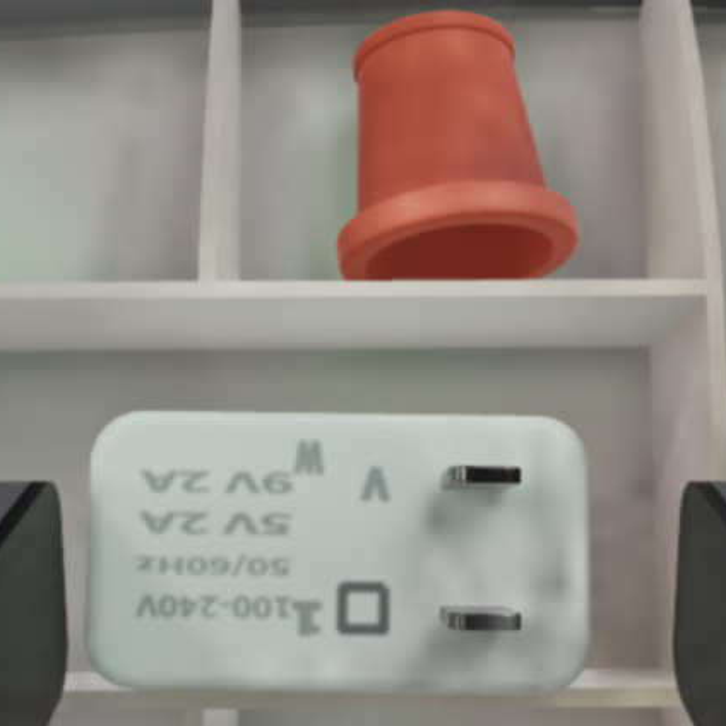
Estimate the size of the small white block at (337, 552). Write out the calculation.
Physical span ≈ 4.9 cm
Opposite edges: (87, 549), (590, 556)
Apparent span = √((590 − 87)² + (556 − 549)²) = 503 px
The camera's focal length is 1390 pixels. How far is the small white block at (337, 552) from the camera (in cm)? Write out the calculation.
Distance from the camera = focal length × physical span ÷ apparent span = 1390 × 4.9 ÷ 503 = 13.5 cm
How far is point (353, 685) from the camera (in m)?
0.133
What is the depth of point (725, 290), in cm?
18.9
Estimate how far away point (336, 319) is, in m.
0.168
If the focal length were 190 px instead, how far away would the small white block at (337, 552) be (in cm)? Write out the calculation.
Distance from the camera = focal length × physical span ÷ apparent span = 190 × 4.9 ÷ 503 = 1.9 cm
